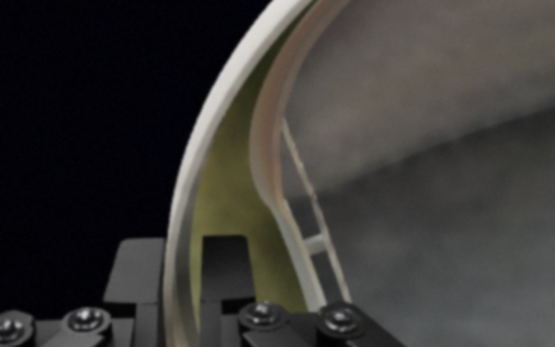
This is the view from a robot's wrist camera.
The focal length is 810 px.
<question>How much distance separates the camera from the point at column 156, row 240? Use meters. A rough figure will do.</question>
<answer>around 0.13 m</answer>
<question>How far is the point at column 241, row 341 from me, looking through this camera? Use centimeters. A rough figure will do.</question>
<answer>around 10 cm</answer>
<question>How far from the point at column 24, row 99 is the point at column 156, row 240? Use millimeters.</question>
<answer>around 1275 mm</answer>
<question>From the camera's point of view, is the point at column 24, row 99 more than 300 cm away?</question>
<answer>no</answer>
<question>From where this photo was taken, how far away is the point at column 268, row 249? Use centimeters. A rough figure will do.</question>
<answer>around 18 cm</answer>
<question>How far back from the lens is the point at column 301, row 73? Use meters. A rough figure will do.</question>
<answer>around 0.14 m</answer>
